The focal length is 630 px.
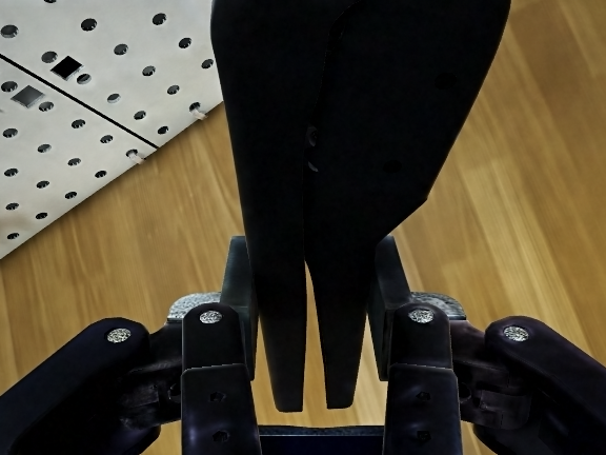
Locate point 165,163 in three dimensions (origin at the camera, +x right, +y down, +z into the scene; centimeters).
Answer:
(-8.9, -4.1, 41.1)

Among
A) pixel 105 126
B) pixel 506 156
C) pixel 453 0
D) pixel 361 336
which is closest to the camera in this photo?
pixel 453 0

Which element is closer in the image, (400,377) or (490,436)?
(400,377)

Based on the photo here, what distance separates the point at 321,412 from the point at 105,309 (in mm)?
156

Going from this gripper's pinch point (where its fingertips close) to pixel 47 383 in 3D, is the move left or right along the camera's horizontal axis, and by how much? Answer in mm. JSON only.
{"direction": "left", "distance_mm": 48}

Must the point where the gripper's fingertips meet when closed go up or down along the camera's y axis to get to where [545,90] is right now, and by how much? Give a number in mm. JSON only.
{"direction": "up", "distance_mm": 84}

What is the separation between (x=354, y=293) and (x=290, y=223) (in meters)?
0.039

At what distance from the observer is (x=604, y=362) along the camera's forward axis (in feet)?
1.006

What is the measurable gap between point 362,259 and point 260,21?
0.074m

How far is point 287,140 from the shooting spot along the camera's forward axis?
0.118m

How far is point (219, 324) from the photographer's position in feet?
0.422

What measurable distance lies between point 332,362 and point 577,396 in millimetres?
102

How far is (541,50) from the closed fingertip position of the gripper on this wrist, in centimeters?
23.4

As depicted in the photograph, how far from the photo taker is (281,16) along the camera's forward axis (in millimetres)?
97

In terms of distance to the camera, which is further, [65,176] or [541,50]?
[65,176]

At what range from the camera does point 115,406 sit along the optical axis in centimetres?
13.1

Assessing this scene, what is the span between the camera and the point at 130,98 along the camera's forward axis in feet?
1.173

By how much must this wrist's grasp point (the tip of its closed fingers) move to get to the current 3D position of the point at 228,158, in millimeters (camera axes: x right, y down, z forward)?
(-49, -53, 217)

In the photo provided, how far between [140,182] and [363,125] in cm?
31.8

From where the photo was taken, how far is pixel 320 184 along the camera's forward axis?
13.3 centimetres

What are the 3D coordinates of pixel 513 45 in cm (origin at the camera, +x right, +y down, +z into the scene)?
(11.6, -10.0, 35.0)

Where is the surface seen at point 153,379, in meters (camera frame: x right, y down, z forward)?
(-0.031, 0.031, 0.129)

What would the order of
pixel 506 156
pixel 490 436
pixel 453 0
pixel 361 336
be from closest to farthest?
1. pixel 453 0
2. pixel 490 436
3. pixel 361 336
4. pixel 506 156

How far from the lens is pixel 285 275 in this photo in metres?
0.156

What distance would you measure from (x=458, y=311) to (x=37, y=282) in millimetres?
356

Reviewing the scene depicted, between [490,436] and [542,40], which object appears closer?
[490,436]

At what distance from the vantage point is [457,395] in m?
0.106
